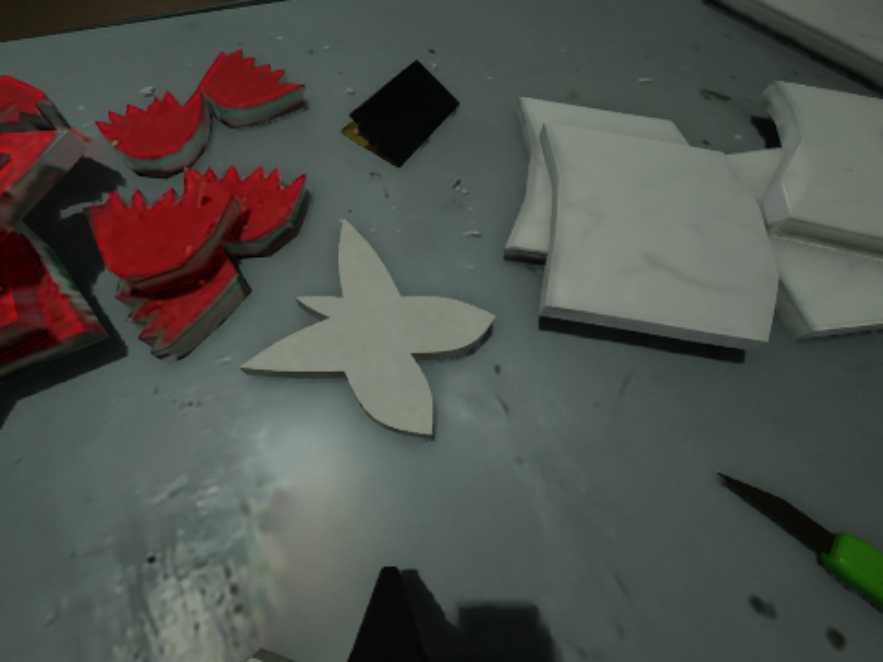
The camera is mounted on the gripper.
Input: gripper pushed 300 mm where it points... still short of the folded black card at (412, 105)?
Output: Nope.
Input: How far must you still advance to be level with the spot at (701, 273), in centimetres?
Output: 7.9 cm.
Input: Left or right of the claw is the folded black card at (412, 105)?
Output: Right.
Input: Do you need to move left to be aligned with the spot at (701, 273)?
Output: Nope.
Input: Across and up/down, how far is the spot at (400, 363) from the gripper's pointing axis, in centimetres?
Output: 0.3 cm right / 4.3 cm up.
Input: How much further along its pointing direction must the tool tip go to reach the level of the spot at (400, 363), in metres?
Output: 0.062 m.
